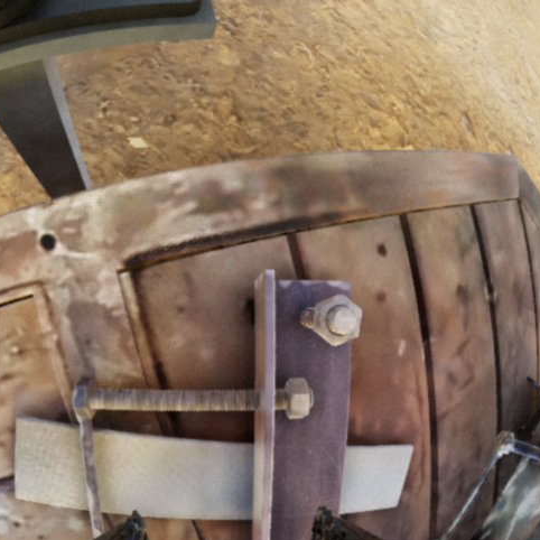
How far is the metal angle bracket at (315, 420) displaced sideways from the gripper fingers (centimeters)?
right 3.5 centimetres
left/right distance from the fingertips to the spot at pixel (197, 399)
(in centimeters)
left 1.1 centimetres
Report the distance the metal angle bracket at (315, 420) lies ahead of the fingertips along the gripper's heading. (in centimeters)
around 6.4 centimetres
